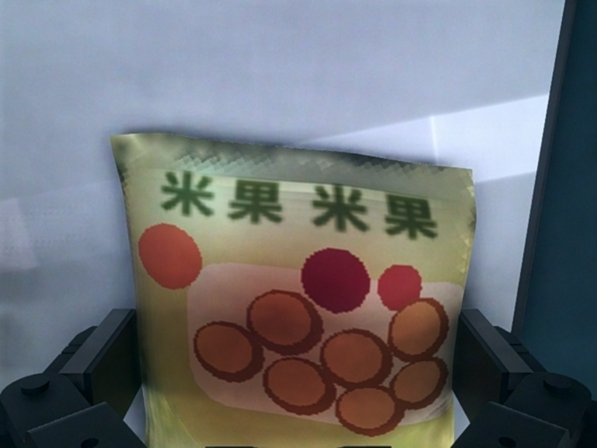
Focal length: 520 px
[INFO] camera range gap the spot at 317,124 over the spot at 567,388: 4.0 cm.
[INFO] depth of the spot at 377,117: 13.8 cm.
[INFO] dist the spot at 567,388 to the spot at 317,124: 8.4 cm.
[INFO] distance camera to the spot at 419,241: 12.5 cm.
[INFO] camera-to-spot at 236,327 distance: 12.2 cm.
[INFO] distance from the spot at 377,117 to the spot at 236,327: 6.6 cm.
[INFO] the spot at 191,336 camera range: 12.5 cm.
